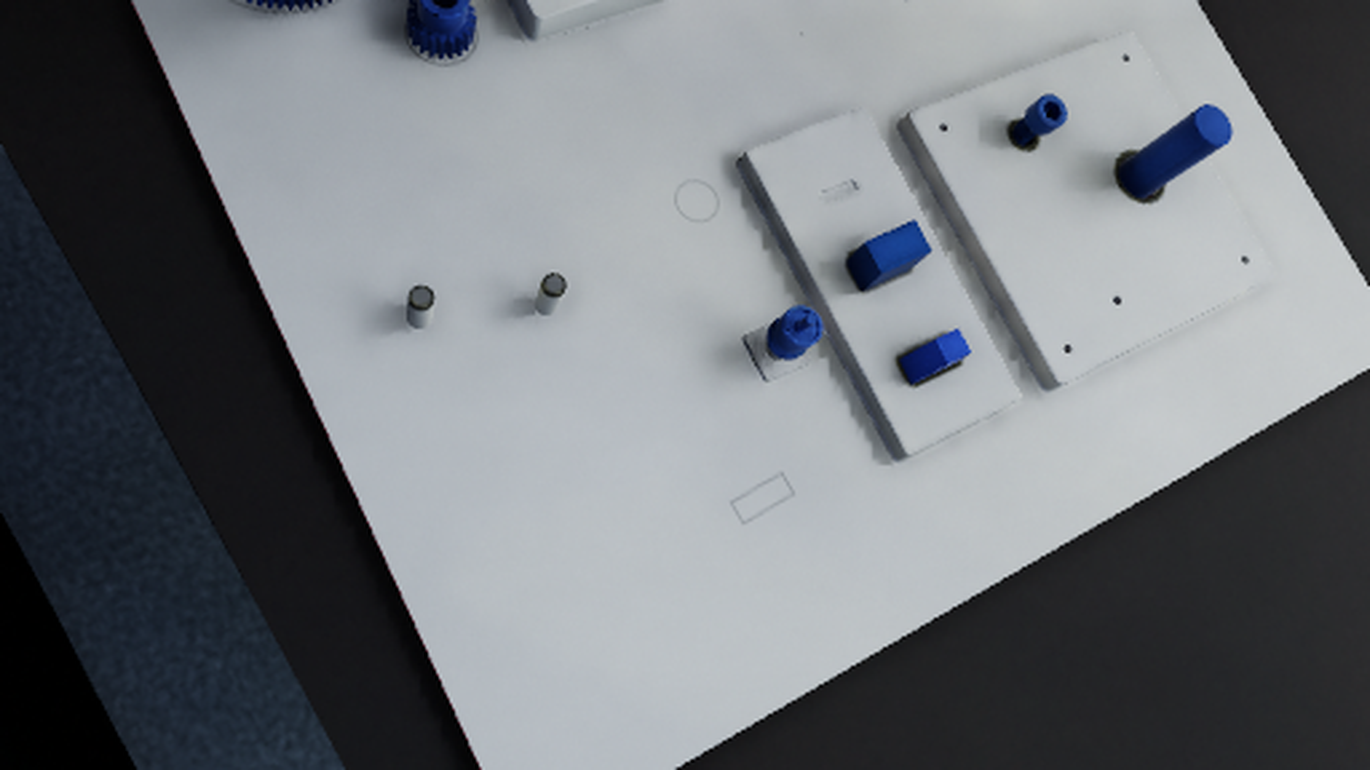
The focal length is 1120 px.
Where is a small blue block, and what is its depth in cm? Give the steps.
Pixel: (911, 362)
Endpoints: (904, 371), (965, 341)
Apparent span = √((965 − 904)² + (371 − 341)²) = 68 px
Physical span ≈ 2.2 cm
Depth = focal length × physical span ÷ apparent span = 1120 × 2.2 ÷ 68 = 36.2 cm
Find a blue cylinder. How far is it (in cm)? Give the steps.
Pixel: (1213, 132)
Endpoints: (1123, 185), (1228, 115)
Apparent span = √((1228 − 1123)² + (185 − 115)²) = 126 px
Physical span ≈ 4.3 cm
Depth = focal length × physical span ÷ apparent span = 1120 × 4.3 ÷ 126 = 38.2 cm
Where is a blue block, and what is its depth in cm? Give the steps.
Pixel: (895, 244)
Endpoints: (851, 273), (925, 236)
Apparent span = √((925 − 851)² + (273 − 236)²) = 83 px
Physical span ≈ 2.7 cm
Depth = focal length × physical span ÷ apparent span = 1120 × 2.7 ÷ 83 = 36.4 cm
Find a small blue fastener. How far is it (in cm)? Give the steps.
Pixel: (1044, 113)
Endpoints: (1017, 143), (1062, 99)
Apparent span = √((1062 − 1017)² + (143 − 99)²) = 63 px
Physical span ≈ 2.3 cm
Depth = focal length × physical span ÷ apparent span = 1120 × 2.3 ÷ 63 = 40.9 cm
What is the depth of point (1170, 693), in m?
0.382
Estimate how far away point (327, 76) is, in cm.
35.8
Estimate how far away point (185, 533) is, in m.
1.100
